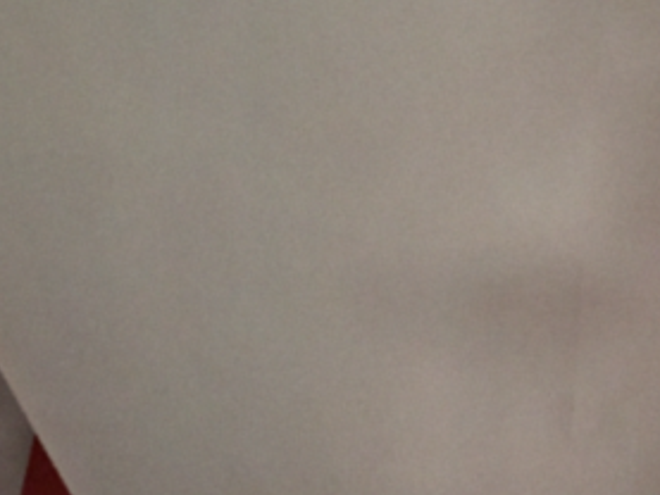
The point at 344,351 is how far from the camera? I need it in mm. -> Depth: 42mm.
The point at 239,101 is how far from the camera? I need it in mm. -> Depth: 38mm.
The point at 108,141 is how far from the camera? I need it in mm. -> Depth: 41mm.
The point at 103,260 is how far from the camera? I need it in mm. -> Depth: 44mm.
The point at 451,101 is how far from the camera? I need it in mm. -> Depth: 37mm.
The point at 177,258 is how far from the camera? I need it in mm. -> Depth: 42mm.
